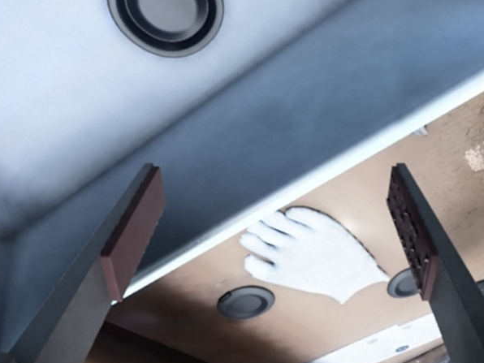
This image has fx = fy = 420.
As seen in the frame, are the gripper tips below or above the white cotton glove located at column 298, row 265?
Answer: above
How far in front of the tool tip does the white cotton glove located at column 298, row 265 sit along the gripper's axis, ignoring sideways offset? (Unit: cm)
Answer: ~19.4 cm
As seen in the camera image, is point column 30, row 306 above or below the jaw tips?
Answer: below
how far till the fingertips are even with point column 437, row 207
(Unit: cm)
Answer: ~22.6 cm
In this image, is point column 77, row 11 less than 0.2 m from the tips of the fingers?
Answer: yes
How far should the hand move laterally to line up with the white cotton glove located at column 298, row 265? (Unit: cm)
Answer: right 1.6 cm
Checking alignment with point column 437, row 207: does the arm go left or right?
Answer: right
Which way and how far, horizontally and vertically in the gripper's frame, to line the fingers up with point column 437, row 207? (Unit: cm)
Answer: right 16.6 cm; down 16.9 cm
